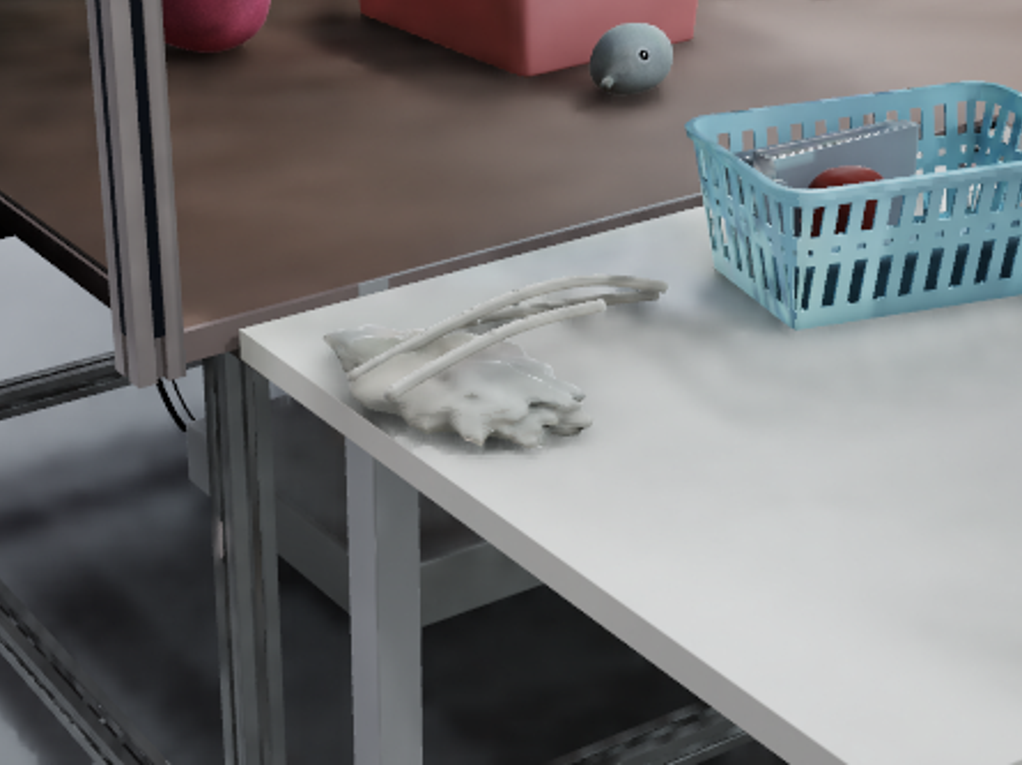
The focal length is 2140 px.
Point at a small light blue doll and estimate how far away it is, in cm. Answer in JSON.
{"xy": [635, 70], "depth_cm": 201.0}
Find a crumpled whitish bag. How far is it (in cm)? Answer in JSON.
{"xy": [490, 387], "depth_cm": 142.8}
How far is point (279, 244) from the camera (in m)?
1.730
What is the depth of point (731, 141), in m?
1.653
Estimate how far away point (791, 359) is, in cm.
151.0
